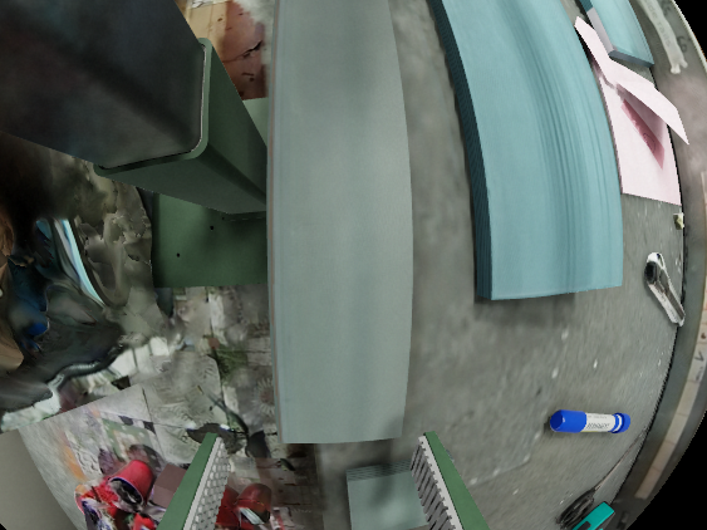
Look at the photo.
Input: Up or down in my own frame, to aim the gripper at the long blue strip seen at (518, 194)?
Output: up
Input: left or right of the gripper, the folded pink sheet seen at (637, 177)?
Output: right
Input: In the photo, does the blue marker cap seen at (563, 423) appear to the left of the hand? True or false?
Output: False.
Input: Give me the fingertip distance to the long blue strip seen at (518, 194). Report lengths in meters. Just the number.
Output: 0.147
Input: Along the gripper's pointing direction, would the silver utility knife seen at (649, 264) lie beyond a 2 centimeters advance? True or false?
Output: True.
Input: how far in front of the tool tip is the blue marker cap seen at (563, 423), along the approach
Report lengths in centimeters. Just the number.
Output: 0.6
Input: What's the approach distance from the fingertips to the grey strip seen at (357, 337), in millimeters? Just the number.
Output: 24
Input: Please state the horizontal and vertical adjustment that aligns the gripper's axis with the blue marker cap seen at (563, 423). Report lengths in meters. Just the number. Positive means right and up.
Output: 0.167, -0.039
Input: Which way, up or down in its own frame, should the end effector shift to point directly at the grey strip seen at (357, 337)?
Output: up
